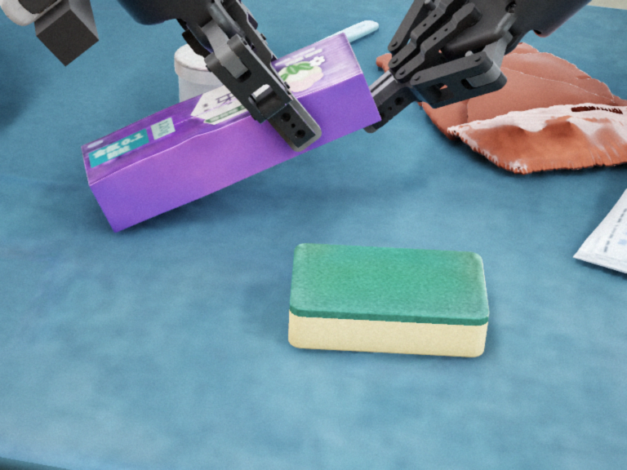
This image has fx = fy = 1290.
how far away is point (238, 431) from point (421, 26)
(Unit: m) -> 0.321
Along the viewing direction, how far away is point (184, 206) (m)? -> 0.857
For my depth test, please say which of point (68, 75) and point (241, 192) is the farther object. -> point (68, 75)
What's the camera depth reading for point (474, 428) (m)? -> 0.678
